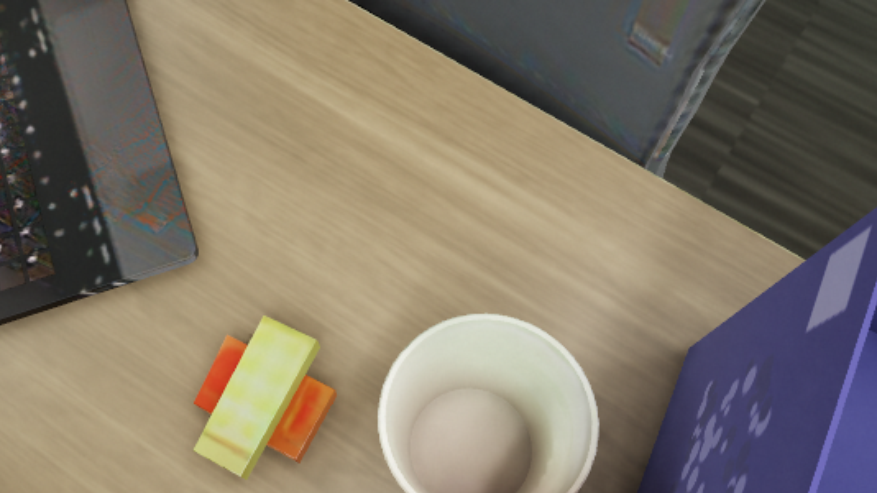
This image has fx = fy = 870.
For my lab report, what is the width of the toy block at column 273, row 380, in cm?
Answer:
3.4 cm.
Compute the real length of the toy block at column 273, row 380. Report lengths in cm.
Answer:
8.1 cm.
